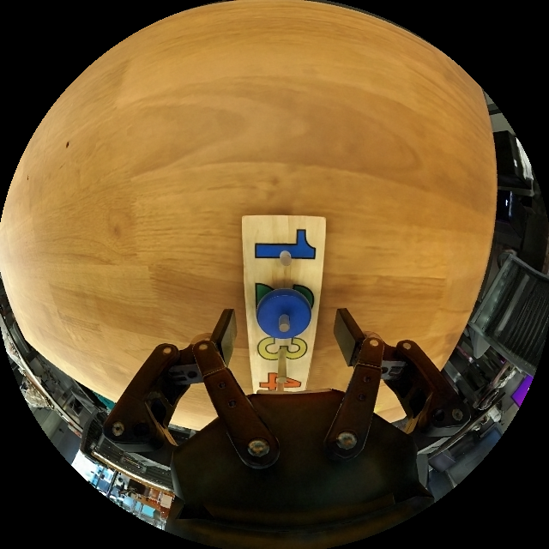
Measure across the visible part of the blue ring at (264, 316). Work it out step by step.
Actual span ≈ 3.7 cm
Edge pixels: (256, 313), (311, 313)
Span in pixels = 311 - 256 = 55 px
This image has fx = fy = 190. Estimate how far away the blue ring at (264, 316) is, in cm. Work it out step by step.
Depth = focal length · actual span / span in pixels = 190 · 3.7 / 55 = 12.8 cm
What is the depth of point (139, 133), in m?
0.10
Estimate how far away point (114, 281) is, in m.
0.14
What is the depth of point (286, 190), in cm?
12.0
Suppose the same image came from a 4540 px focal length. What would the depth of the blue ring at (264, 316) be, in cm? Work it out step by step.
Depth = focal length · actual span / span in pixels = 4540 · 3.7 / 55 = 305.4 cm
